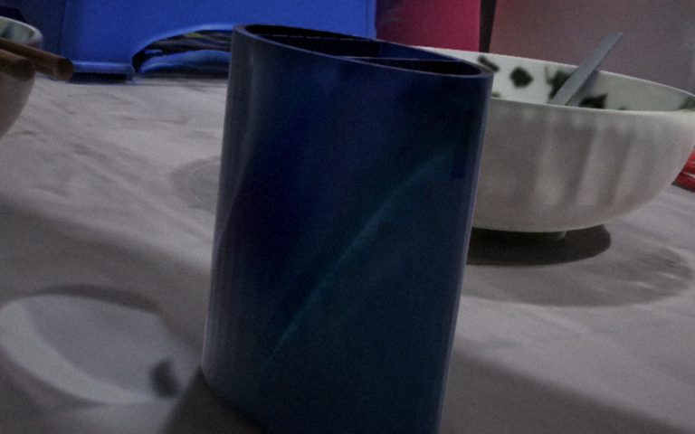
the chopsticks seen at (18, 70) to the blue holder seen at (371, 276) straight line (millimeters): 139
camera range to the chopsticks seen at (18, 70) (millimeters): 335
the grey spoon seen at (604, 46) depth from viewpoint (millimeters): 591
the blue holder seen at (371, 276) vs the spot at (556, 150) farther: spot at (556, 150)
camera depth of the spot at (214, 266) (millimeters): 306
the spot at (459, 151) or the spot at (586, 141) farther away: spot at (586, 141)
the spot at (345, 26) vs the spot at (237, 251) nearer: spot at (237, 251)
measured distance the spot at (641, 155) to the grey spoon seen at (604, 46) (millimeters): 161
